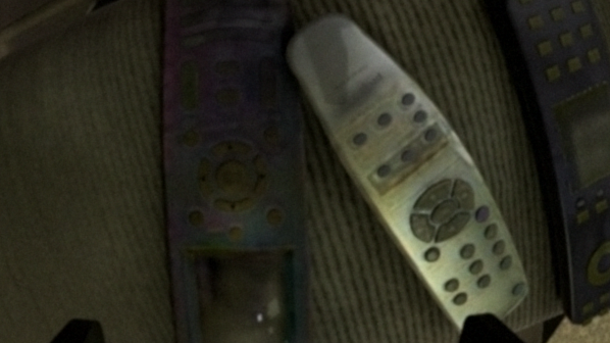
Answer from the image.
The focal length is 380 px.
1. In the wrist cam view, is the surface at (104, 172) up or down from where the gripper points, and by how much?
Up by 2.7 cm.
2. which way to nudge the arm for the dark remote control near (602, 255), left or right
Right.
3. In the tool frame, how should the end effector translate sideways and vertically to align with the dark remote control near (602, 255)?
Right by 18.3 cm / down by 1.2 cm.
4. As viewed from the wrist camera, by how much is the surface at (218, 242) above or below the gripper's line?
Up by 0.3 cm.
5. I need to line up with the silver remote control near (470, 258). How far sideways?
Right by 8.4 cm.
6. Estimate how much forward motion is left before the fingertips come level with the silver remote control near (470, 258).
Approx. 6.3 cm.
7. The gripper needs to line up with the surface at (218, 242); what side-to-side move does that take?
Left by 2.3 cm.
